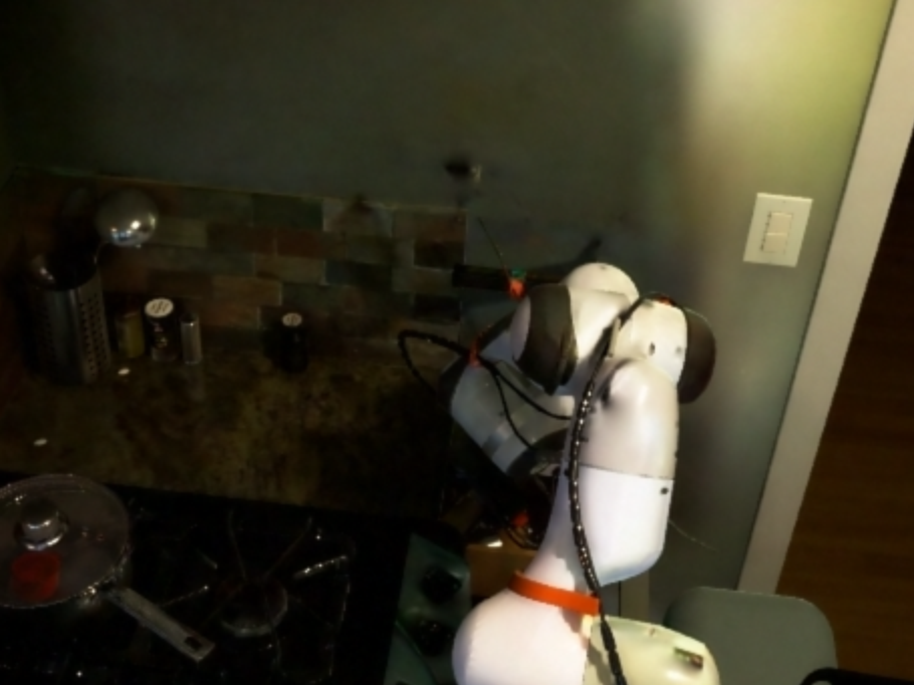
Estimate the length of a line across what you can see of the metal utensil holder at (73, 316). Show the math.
Actual size ~ 20.1 cm
Opposite edges: (57, 249), (80, 385)
Apparent size = sqrt((80 - 57)**2 + (385 - 249)**2) = 138 px
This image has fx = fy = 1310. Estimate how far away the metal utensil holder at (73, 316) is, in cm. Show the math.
Depth = focal length * actual size / apparent size = 1310 * 20.1 / 138 = 190.8 cm
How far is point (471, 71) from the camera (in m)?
1.71
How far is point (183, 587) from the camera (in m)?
1.64
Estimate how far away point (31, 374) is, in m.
1.93
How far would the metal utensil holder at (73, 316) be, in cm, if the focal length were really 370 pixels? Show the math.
Depth = focal length * actual size / apparent size = 370 * 20.1 / 138 = 53.9 cm
